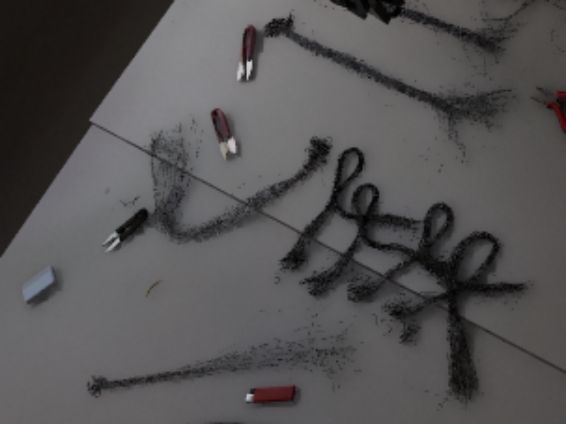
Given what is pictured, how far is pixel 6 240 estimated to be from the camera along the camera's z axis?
383.2cm

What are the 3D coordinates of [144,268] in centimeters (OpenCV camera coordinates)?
(-20.9, 8.5, 244.9)

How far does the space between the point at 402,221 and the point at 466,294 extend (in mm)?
170

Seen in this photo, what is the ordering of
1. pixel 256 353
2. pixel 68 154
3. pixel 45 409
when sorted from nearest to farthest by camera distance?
pixel 256 353 → pixel 45 409 → pixel 68 154

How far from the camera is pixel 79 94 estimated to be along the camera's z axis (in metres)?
3.950

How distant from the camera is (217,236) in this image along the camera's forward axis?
7.859 feet

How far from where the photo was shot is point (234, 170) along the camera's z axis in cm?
242.6

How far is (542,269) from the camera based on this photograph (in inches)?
79.64

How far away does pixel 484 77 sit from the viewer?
2236 millimetres

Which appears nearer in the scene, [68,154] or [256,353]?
[256,353]

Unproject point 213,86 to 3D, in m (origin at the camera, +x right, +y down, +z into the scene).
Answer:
(-0.109, -0.198, 2.545)

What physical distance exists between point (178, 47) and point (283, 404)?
0.729 meters

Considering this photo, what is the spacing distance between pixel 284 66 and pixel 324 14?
0.103 m

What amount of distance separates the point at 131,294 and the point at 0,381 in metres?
0.256

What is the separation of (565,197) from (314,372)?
41.3 cm

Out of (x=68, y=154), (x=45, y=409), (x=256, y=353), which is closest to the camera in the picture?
(x=256, y=353)

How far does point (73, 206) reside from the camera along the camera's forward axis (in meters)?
2.611

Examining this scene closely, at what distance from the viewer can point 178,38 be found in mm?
2653

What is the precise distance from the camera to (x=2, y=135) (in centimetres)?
403.9

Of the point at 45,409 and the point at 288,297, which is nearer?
the point at 288,297

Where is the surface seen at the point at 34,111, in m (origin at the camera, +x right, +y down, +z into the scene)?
(-0.613, -0.250, 4.016)

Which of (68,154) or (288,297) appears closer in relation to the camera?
(288,297)

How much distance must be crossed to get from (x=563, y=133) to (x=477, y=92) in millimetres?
169
